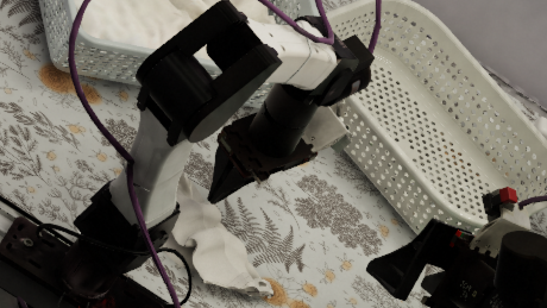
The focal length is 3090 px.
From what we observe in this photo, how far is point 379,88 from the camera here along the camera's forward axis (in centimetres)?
397.3

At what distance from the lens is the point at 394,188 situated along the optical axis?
380.7cm

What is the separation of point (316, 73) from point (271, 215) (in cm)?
40.5

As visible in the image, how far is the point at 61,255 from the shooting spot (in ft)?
11.459

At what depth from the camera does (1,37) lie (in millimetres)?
3695

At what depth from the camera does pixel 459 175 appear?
12.914ft

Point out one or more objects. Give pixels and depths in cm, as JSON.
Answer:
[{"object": "white oval basket", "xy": [445, 119], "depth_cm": 398.9}]

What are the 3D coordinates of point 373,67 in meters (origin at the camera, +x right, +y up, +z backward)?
(0.130, 0.112, -3.995)

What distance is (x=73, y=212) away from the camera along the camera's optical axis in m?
3.560

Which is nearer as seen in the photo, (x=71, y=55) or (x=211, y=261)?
(x=71, y=55)

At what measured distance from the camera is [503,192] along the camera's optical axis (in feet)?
11.335

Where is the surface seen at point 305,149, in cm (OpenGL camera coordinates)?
(3.6, 0.5, -353.9)

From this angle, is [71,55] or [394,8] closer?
[71,55]

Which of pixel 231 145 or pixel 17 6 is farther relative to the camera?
pixel 17 6

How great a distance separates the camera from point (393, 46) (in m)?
4.007

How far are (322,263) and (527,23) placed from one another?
21.72 inches

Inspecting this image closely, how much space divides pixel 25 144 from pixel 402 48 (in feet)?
2.052

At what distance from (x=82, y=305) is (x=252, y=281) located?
0.234 meters
